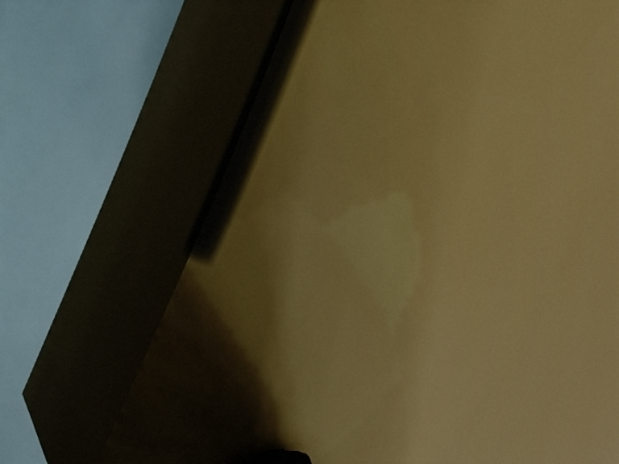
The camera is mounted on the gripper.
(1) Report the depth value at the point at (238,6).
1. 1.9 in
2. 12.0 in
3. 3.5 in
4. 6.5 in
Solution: 3. 3.5 in
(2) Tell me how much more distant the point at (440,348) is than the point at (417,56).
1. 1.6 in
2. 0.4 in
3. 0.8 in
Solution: 3. 0.8 in
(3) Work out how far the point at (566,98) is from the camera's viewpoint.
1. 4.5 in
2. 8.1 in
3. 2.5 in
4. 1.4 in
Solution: 1. 4.5 in
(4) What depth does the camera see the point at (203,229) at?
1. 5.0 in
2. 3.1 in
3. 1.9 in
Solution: 2. 3.1 in
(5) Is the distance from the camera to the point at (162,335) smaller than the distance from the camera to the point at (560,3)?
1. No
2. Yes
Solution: 2. Yes
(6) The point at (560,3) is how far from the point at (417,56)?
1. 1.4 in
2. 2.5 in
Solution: 1. 1.4 in
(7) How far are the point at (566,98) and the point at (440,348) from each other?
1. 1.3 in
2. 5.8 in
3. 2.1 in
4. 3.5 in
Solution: 3. 2.1 in
